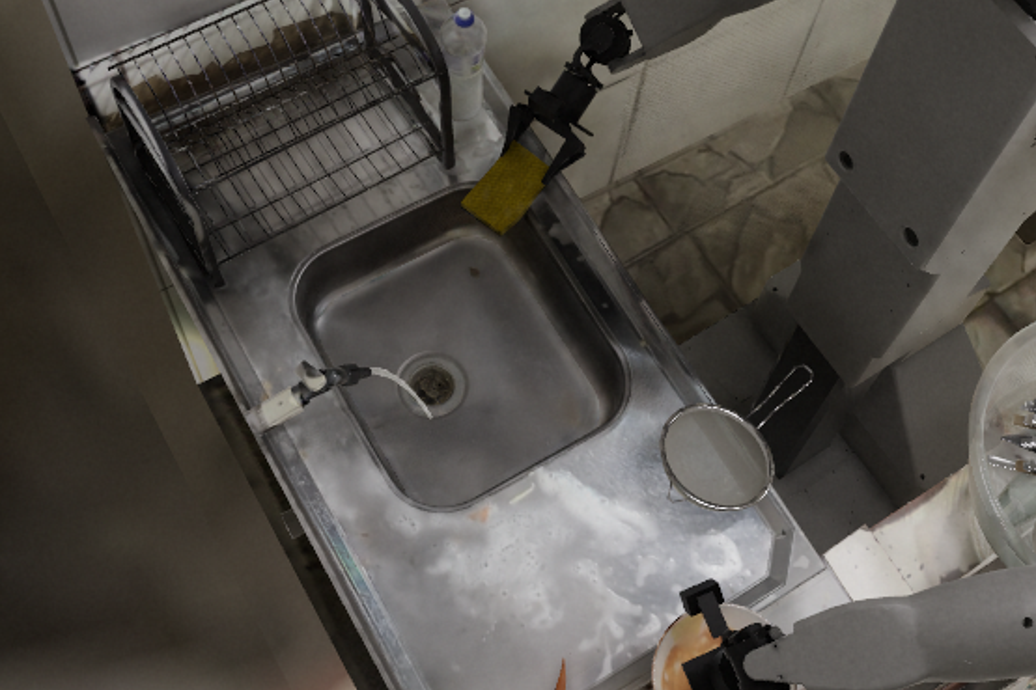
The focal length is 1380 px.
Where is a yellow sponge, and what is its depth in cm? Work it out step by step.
Pixel: (503, 189)
Endpoints: (479, 222), (536, 156)
Size in the image = sqrt((536 - 479)**2 + (222 - 156)**2) = 87 px
Physical size ~ 12.6 cm
Depth = focal length * physical size / size in the image = 1380 * 12.6 / 87 = 199.9 cm
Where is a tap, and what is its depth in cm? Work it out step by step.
Pixel: (269, 418)
Endpoints: (248, 425), (358, 365)
Size in the image = sqrt((358 - 248)**2 + (425 - 365)**2) = 125 px
Physical size ~ 13.9 cm
Depth = focal length * physical size / size in the image = 1380 * 13.9 / 125 = 153.5 cm
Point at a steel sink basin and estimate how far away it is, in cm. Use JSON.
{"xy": [551, 288], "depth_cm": 197.1}
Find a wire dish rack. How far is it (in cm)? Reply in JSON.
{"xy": [144, 129], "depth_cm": 164.3}
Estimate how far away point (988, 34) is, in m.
1.304
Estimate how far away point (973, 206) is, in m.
1.500
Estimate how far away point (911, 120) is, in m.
1.474
